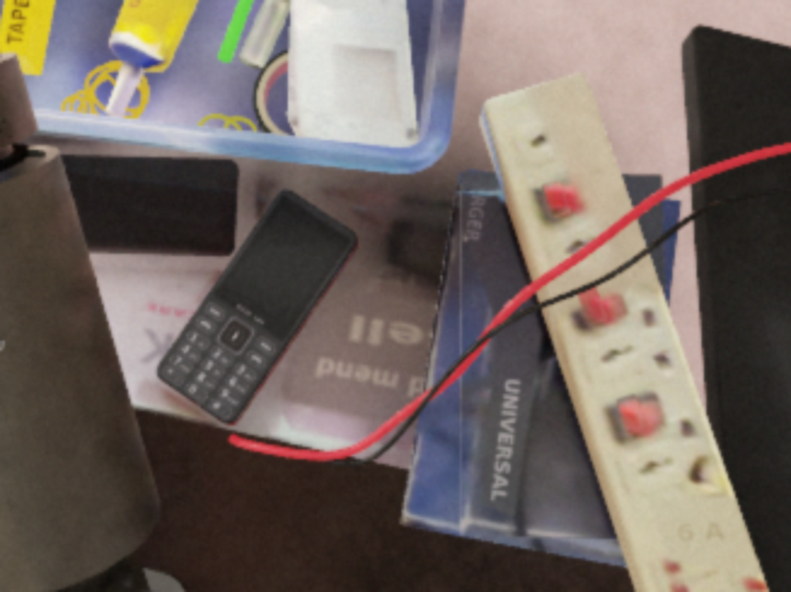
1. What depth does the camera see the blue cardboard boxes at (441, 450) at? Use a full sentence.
The distance between the lens and the blue cardboard boxes at (441, 450) is 59.1 cm.
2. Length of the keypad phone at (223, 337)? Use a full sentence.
In the real world, the longest dimension of the keypad phone at (223, 337) is about 11.2 cm.
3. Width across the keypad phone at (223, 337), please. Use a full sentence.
The real-world width of the keypad phone at (223, 337) is close to 4.8 cm.
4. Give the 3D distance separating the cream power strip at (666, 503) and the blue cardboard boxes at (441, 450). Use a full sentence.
Measured point to point, the cream power strip at (666, 503) and the blue cardboard boxes at (441, 450) are 10.3 cm apart.
